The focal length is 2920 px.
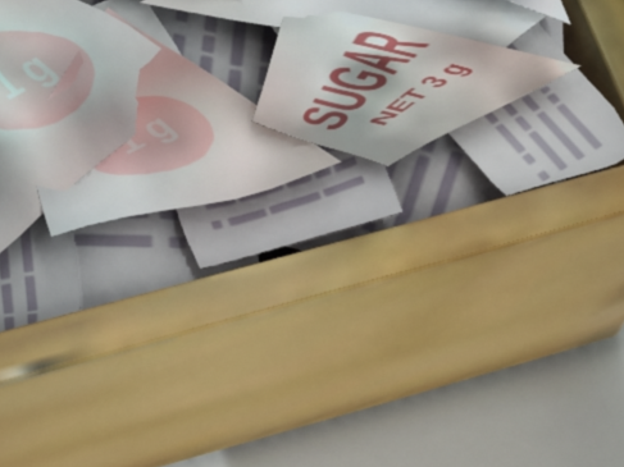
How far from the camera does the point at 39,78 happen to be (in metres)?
0.449

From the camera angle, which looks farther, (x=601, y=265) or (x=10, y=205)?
(x=601, y=265)

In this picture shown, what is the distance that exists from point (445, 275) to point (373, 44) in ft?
0.127

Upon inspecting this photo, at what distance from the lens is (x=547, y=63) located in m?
0.464

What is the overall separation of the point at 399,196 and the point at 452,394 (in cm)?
5.8

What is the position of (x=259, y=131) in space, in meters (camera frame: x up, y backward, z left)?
(0.016, -0.452, 0.008)

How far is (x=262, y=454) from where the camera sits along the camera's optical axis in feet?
1.628

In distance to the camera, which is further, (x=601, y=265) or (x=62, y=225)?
(x=601, y=265)

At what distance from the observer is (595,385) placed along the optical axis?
0.511 meters

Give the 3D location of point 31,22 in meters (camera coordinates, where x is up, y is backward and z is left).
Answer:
(0.033, -0.454, 0.044)

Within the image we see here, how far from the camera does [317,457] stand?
497 mm

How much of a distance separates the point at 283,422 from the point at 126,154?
0.069m

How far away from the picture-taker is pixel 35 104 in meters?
0.447

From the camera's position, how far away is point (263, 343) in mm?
452

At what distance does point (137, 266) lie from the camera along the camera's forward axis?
0.447 meters

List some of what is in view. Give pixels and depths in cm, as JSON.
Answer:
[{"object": "small packet", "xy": [183, 132], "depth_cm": 44.9}, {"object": "sugar packet", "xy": [329, 72], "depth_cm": 45.5}]

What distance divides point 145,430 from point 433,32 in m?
0.079

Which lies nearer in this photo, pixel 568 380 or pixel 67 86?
pixel 67 86
